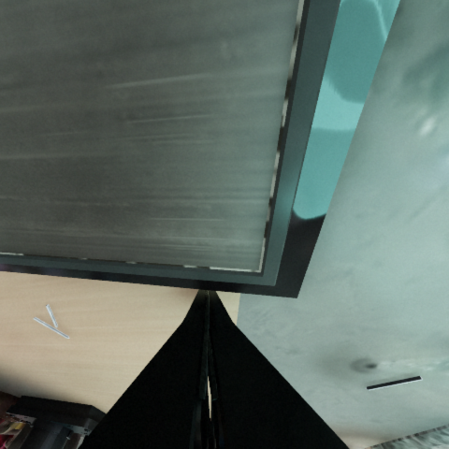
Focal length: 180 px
**Question:** whats the distance gripper tips -> the spot at pixel (87, 404)
I need it in mm. Digits only.
**Answer:** 382

**Question:** Before grasping the spot at pixel (48, 412), what lateral and vertical alignment move is needed in mm? Digits only. Count right and up as positive.
**Answer:** (-262, -338)

**Question:** How far ahead of the fingertips is the spot at pixel (48, 412), measured along the gripper's pointing direction in mm? Digits only.
**Answer:** 88

